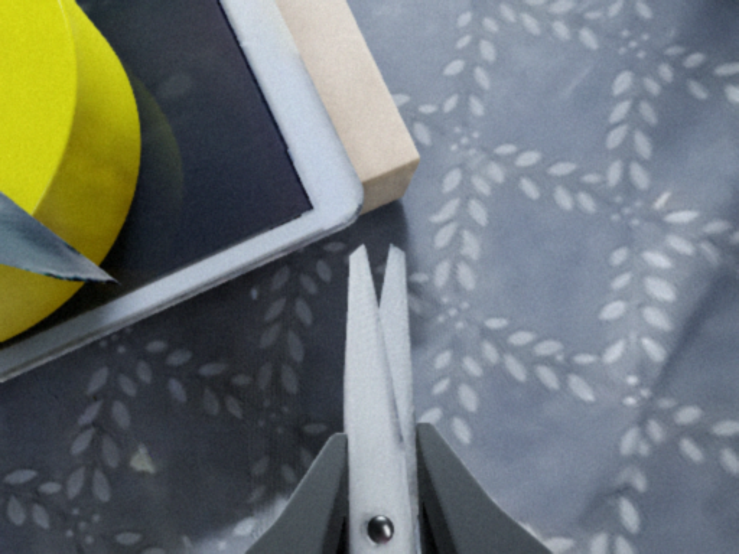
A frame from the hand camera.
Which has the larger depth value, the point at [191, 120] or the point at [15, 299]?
the point at [191, 120]
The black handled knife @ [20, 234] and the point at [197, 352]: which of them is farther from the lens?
the point at [197, 352]
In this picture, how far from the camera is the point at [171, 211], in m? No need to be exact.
0.19 metres
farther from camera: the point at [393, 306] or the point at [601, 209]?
the point at [601, 209]
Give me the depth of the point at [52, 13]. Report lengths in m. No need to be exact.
0.15 metres
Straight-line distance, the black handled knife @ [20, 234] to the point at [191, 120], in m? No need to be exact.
0.07 metres
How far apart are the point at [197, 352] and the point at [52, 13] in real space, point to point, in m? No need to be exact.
0.13 metres
